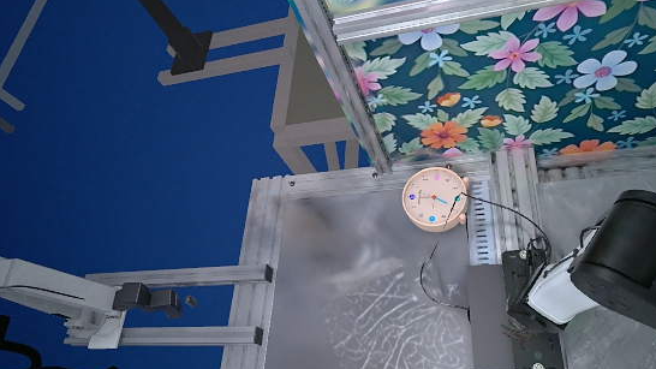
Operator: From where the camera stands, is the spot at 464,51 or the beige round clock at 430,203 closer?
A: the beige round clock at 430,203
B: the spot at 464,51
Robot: B
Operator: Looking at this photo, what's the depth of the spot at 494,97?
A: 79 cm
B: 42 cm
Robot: A
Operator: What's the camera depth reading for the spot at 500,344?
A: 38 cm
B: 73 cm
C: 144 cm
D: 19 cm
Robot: B
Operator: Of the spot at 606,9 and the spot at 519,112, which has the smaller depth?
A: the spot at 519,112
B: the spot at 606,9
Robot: B
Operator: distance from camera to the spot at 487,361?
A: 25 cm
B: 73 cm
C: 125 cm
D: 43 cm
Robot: B
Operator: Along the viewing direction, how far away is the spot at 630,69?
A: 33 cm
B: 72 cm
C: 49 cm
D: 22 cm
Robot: B
